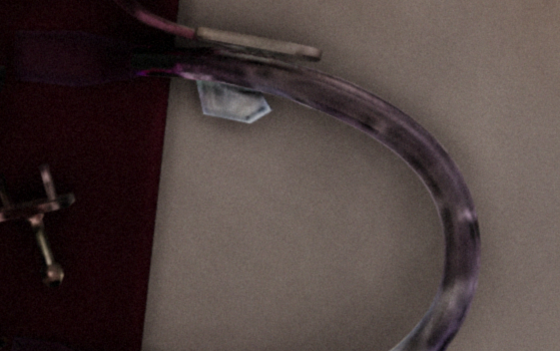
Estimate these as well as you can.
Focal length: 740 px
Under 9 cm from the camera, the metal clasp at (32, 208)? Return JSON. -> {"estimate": false}
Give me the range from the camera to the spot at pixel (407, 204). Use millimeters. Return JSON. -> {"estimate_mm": 239}
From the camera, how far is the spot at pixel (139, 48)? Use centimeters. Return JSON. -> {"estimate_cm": 21.8}
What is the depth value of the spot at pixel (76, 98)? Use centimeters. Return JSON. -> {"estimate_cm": 22.8}
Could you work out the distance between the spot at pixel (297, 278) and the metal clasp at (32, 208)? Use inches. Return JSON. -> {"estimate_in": 3.5}
